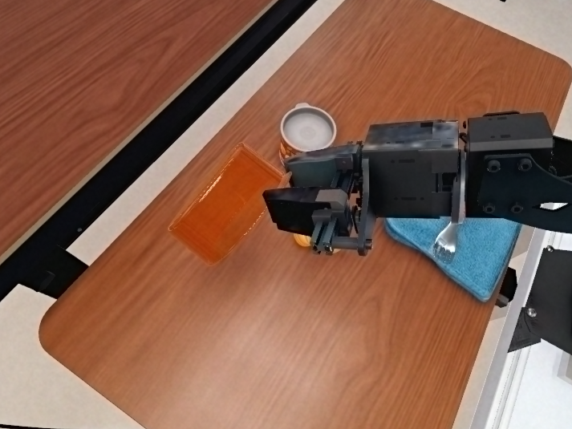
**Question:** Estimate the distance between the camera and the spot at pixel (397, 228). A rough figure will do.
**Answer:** 40 cm

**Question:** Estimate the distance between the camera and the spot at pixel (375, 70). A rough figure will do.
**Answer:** 53 cm

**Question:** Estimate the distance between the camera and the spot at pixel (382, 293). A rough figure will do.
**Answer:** 38 cm

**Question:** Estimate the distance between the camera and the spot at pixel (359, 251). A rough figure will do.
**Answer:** 17 cm

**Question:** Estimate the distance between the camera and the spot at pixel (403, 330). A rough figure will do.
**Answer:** 37 cm

